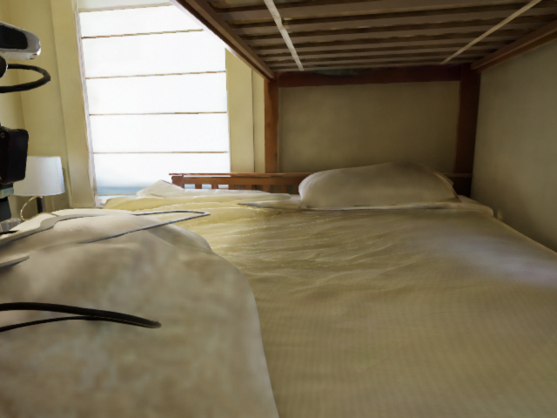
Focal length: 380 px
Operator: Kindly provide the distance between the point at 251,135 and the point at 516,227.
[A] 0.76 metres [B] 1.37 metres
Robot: B
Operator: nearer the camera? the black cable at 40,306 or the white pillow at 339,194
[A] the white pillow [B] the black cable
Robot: B
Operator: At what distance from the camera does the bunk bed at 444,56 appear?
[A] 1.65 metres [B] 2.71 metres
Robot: A
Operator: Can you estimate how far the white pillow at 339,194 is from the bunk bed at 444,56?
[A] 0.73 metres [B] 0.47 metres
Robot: A
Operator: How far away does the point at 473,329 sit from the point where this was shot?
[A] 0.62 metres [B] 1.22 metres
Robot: A
